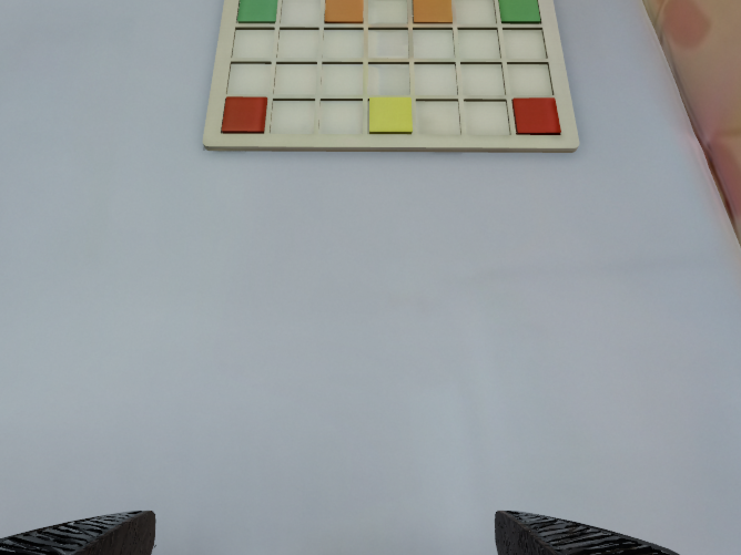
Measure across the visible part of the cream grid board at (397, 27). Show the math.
True size ~ 22.0 cm
Endpoints: (219, 27), (557, 27)
Size in pixels = 557 - 219 = 338 px
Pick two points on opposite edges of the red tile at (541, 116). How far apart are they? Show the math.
True size ~ 2.7 cm
Endpoints: (513, 116), (559, 116)
Size in pixels = 559 - 513 = 46 px
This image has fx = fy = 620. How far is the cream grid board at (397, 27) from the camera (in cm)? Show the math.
Distance from the camera = focal length * true size / size in pixels = 620 * 22.0 / 338 = 40.4 cm
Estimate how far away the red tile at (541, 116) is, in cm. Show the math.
Distance from the camera = focal length * true size / size in pixels = 620 * 2.7 / 46 = 36.4 cm
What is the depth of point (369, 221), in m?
0.35
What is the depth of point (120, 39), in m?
0.41
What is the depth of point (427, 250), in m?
0.34
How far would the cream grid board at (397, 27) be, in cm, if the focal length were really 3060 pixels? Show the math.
Distance from the camera = focal length * true size / size in pixels = 3060 * 22.0 / 338 = 199.2 cm
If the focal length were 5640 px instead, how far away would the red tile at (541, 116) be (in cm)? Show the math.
Distance from the camera = focal length * true size / size in pixels = 5640 * 2.7 / 46 = 331.0 cm
